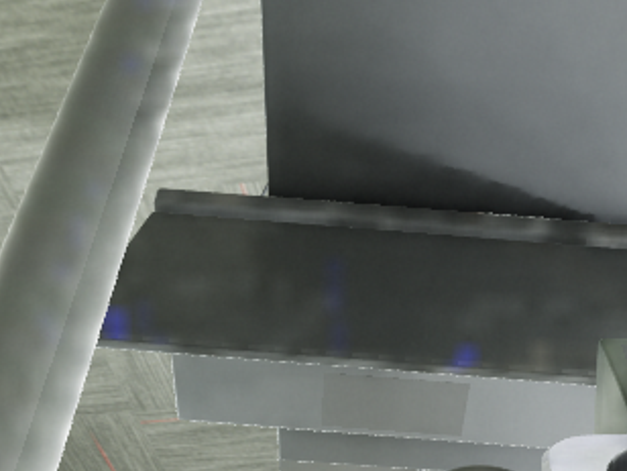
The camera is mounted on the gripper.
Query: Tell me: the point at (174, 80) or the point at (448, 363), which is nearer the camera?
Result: point at (174, 80)
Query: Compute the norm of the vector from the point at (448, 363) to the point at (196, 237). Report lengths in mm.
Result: 220
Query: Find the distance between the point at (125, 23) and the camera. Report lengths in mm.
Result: 398
